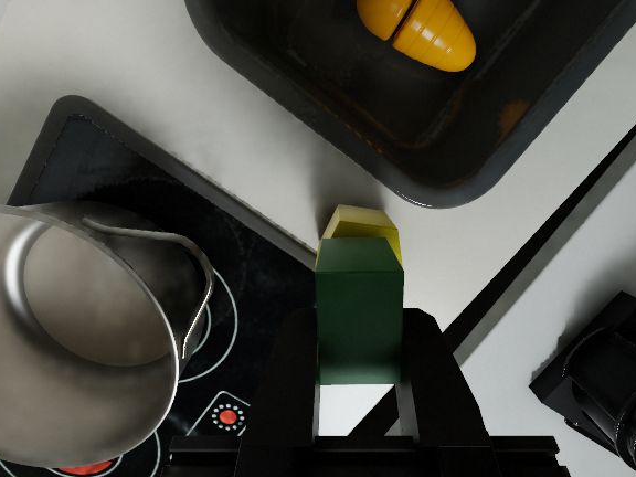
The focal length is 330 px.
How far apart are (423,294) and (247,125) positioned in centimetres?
13.3

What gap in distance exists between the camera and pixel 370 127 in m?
0.21

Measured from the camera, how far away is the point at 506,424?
1.136 feet

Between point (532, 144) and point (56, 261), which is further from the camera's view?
point (56, 261)

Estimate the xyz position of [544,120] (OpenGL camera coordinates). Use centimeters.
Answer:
(11.1, 5.7, -15.2)

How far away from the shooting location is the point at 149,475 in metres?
0.23

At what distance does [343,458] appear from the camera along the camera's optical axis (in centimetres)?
8.4

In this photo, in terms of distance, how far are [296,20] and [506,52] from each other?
13.4 cm

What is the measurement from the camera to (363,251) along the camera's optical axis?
0.11m

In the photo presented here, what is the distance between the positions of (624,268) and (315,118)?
0.33 m

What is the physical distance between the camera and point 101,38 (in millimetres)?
159

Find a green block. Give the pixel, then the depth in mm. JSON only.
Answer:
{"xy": [351, 307], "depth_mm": 95}

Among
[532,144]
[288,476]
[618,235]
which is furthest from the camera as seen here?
[618,235]

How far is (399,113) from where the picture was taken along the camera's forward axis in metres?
0.22

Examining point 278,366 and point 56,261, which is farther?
point 56,261

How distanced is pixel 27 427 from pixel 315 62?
0.25 metres

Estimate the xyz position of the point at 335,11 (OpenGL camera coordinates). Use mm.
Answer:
(12, 142, -203)

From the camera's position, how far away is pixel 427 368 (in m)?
0.09

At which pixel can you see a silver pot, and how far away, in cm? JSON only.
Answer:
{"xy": [44, 352], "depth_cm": 19.8}
